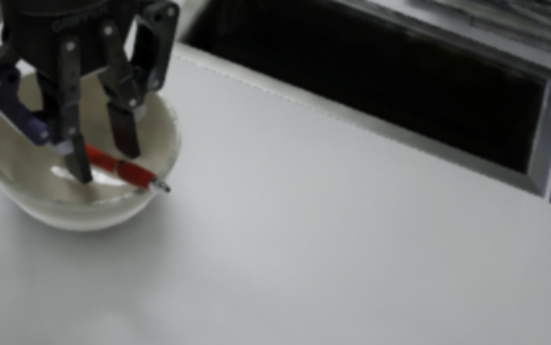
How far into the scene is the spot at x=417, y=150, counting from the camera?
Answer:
Its depth is about 67.3 centimeters.
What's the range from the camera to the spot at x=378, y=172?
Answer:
That's 64.9 centimeters.
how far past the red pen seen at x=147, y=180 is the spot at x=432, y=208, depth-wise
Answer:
13.1 centimeters, approximately.
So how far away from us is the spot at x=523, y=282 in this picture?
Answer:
That's 60.4 centimeters.
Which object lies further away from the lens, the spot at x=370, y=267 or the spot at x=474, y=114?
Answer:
the spot at x=474, y=114
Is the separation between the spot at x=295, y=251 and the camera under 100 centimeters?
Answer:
yes
